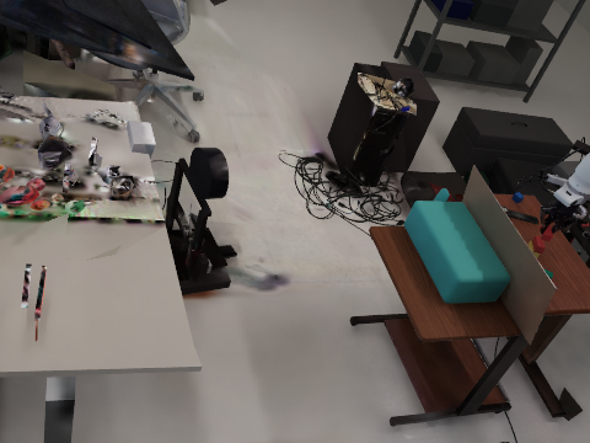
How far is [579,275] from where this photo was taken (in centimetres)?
236.0

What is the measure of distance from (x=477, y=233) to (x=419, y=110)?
1397 millimetres

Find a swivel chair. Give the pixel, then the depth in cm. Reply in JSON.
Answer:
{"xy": [192, 133], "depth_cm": 356.3}

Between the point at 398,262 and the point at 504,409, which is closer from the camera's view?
the point at 398,262

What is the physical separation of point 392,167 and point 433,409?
5.421 ft

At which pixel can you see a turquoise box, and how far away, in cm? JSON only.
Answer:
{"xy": [449, 249], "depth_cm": 227.5}

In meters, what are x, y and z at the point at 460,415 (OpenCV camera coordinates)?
(0.660, 0.771, 2.619)

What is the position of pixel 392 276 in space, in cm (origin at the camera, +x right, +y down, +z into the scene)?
(34.3, 19.1, 230.5)

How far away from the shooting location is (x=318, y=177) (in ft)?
12.018

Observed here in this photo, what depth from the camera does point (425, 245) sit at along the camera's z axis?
7.759ft

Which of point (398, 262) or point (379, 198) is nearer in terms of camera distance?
point (398, 262)

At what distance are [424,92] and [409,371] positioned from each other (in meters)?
1.626

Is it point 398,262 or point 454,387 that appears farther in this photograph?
point 454,387

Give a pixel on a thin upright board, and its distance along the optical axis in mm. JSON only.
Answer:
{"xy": [523, 303], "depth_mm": 2216}

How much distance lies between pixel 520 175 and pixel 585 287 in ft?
5.283

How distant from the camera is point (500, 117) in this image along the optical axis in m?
4.078

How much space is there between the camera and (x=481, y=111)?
13.345ft

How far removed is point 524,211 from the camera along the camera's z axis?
2.575 m

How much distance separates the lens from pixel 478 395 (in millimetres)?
2547

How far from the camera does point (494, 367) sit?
95.17 inches
